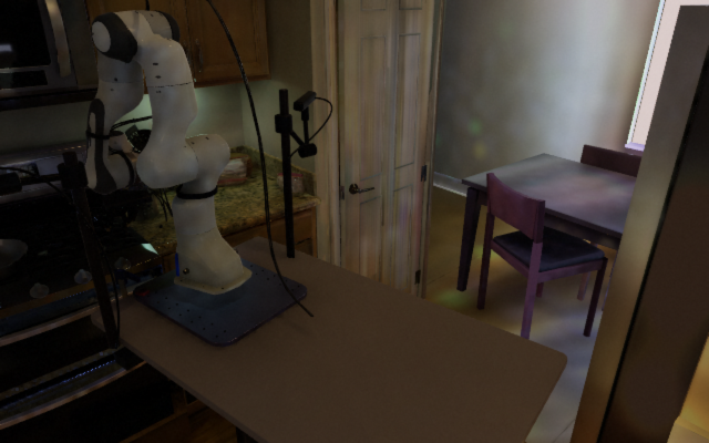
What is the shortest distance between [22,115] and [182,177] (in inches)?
45.51

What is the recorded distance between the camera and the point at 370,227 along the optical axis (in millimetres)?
2561

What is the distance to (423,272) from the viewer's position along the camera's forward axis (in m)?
3.069

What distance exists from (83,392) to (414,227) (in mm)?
1789

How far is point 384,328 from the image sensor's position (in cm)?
130.7

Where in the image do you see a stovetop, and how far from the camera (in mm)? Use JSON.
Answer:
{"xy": [32, 250], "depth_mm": 1741}

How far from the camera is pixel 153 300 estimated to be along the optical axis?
54.86 inches

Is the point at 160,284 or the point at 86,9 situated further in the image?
the point at 86,9

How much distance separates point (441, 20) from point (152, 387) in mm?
2101

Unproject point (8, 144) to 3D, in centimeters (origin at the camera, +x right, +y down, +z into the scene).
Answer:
(-135.9, -30.2, 197.2)

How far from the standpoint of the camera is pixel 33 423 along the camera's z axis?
1659 millimetres

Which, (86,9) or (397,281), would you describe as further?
(397,281)

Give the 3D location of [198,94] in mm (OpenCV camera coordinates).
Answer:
(-751, -612, 2423)

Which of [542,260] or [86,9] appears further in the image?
[542,260]

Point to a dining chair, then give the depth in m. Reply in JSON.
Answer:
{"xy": [540, 260], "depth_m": 2.471}

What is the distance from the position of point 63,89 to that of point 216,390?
3.967 feet

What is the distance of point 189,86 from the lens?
1240 millimetres

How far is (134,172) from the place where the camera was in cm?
142.5

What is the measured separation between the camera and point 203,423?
7.330 feet
